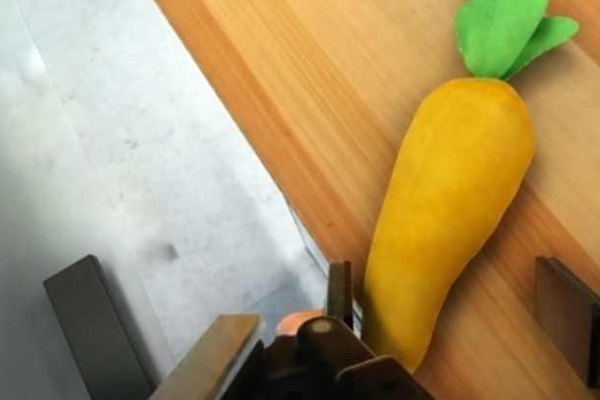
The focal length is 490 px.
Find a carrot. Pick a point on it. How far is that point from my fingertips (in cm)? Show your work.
Where the fingertips would meet: at (440, 277), depth ~ 16.3 cm
Carrot: at (457, 211), depth ~ 14.8 cm
Forward = object depth - fingertip depth = 14.8 - 16.3 = -1.5 cm
Right of the fingertips ~ 0.3 cm
Down from the fingertips ~ -2.4 cm
Distance = sqrt(forward**2 + right**2 + down**2) = sqrt((-1.5)**2 + 0.3**2 + (-2.4)**2) = 2.8 cm
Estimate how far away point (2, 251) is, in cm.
72.7
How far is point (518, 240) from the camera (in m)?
0.176
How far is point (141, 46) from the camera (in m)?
0.870
